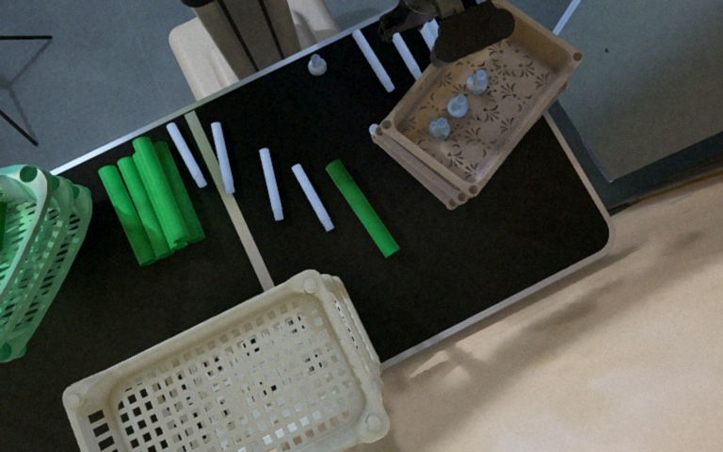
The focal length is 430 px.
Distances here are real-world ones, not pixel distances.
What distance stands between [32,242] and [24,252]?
0.02 m

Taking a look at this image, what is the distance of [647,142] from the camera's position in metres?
1.30

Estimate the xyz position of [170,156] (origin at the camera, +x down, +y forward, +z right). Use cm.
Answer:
(-12.9, 80.7, -35.5)

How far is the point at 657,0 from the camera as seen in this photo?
1.04 metres

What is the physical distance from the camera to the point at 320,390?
17.75 inches

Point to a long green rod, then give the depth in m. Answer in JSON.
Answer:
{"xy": [126, 171], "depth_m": 0.793}

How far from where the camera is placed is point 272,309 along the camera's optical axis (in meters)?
0.46

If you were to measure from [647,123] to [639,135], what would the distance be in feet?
0.18

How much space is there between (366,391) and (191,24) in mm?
1317

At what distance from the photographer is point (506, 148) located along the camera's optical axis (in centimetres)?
69.5

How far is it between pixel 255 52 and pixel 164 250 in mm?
573

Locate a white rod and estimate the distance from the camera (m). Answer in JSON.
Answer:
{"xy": [406, 56], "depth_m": 0.824}

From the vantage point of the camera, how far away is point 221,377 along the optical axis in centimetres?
45.5

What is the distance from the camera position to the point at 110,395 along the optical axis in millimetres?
456

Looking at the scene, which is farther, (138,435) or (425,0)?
(425,0)

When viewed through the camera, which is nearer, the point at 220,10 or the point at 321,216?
the point at 321,216

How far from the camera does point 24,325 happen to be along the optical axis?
789 millimetres

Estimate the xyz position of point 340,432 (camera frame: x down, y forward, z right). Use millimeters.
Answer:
(211, 443, -22)

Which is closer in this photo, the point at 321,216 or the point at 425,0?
the point at 425,0

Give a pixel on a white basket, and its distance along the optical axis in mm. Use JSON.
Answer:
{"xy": [177, 346], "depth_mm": 453}
